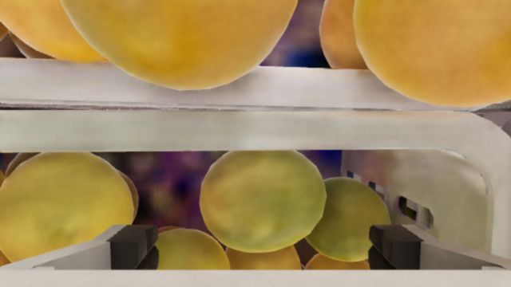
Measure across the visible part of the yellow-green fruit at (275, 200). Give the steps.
True span ~ 6.3 cm
Opposite edges: (199, 202), (325, 200)
Span in the image = sqrt((325 - 199)**2 + (202 - 200)**2) = 126 px
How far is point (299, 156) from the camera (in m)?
0.14
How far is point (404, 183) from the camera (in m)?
0.17
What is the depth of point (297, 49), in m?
0.16
